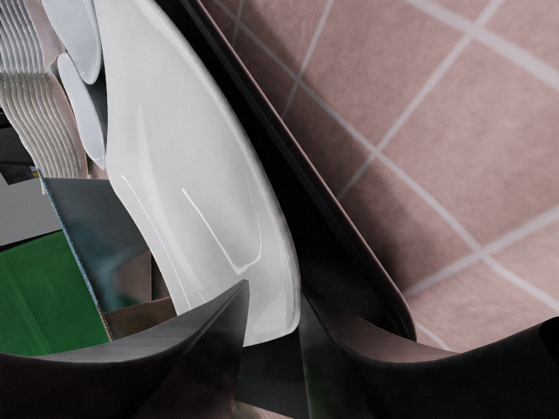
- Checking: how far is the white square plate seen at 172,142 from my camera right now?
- 18.6cm
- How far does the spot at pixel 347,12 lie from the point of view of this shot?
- 8.5cm
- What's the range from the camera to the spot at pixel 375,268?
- 8.1cm
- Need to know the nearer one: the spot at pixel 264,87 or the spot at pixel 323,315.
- the spot at pixel 323,315
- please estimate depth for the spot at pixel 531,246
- 6.6cm
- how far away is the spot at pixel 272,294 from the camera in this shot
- 14.1cm
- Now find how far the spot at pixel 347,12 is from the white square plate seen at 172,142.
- 14.4cm
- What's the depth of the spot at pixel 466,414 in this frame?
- 1.6cm
